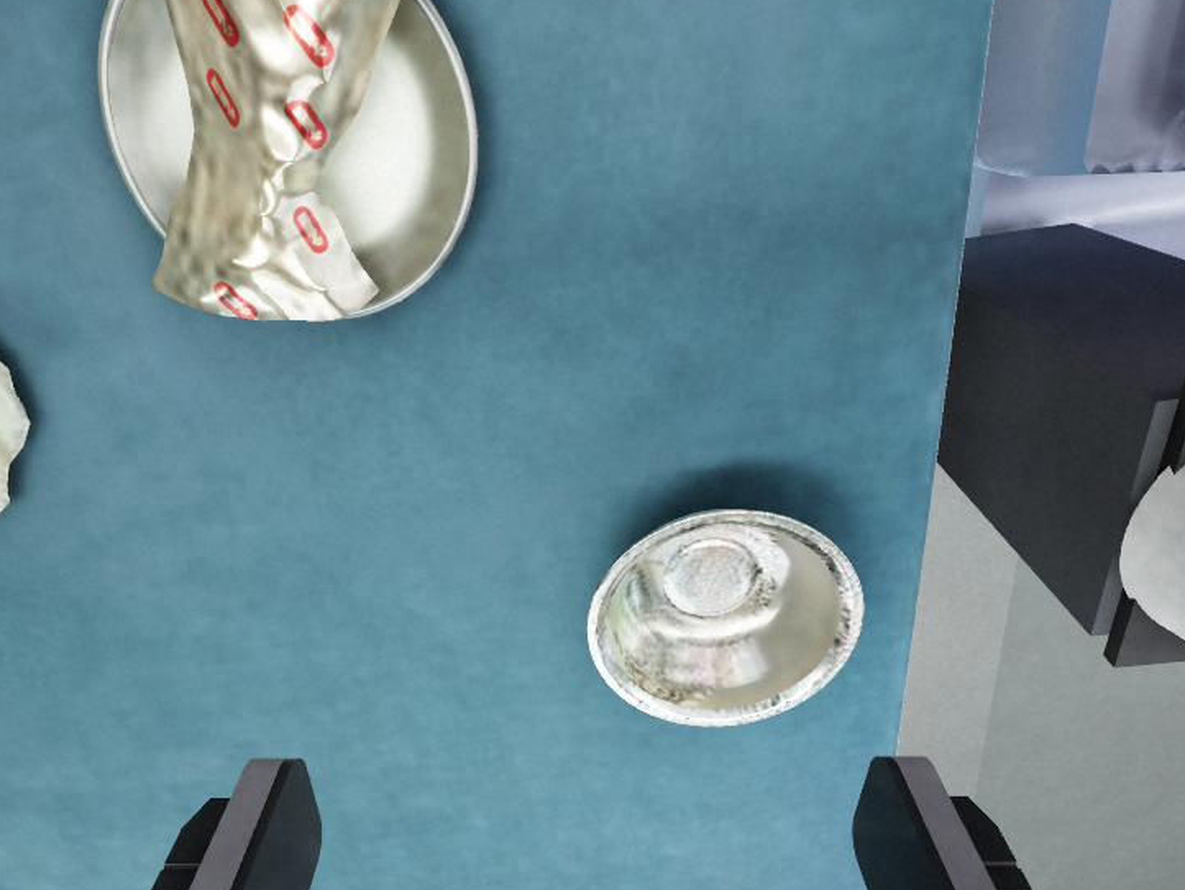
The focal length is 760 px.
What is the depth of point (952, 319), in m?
0.328
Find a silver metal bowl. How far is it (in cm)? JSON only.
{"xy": [765, 598], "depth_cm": 40.3}
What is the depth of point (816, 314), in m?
0.327
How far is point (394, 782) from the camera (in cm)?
48.7
